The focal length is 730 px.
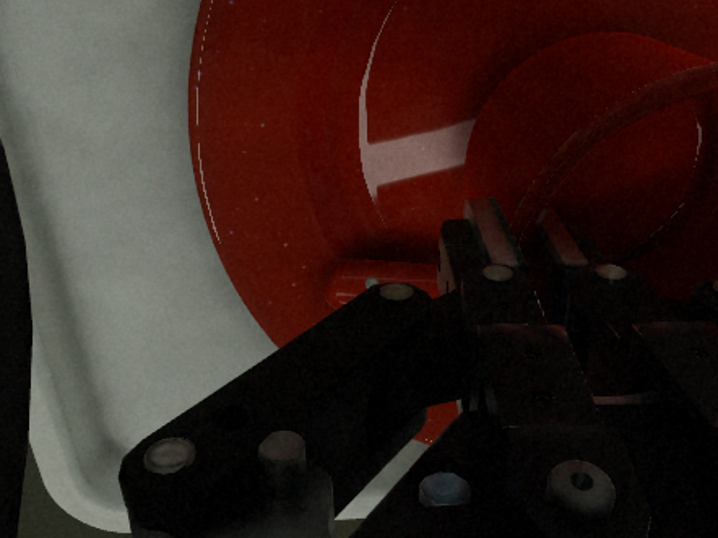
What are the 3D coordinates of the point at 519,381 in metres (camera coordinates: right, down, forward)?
(0.020, 0.014, 0.093)

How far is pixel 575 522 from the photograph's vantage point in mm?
70

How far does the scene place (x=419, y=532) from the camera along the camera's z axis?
0.080 meters

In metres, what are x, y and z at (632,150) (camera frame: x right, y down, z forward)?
(0.084, -0.037, 0.222)

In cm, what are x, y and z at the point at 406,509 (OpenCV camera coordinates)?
(0.5, 2.6, 8.3)

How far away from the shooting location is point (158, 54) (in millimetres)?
234

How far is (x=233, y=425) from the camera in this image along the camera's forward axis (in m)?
0.098

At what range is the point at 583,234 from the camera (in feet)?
0.512

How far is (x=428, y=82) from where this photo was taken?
0.776 ft

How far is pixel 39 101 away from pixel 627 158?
190mm

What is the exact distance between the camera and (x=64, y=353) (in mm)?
276

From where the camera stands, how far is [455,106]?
0.240 metres

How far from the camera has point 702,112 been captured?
0.219m
